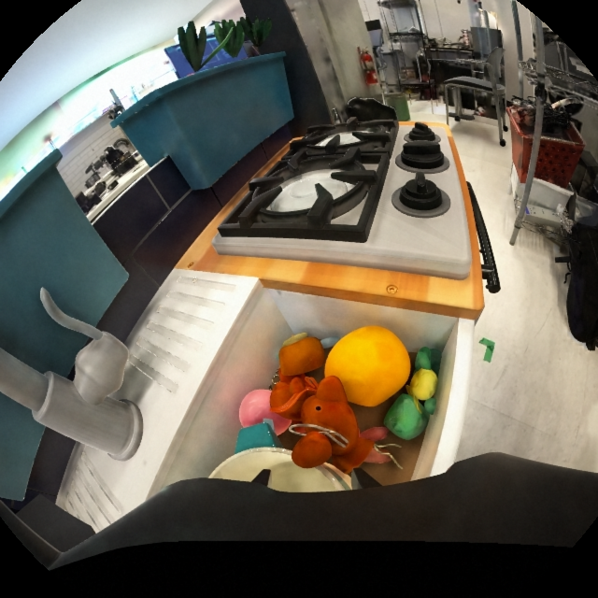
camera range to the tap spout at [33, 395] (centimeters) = 7.8
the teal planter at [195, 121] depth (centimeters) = 18.7
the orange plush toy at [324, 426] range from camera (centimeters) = 14.1
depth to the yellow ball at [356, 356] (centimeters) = 16.2
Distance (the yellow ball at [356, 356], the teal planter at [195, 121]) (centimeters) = 24.9
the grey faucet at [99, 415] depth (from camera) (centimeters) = 11.6
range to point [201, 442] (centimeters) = 16.1
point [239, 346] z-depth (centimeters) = 19.1
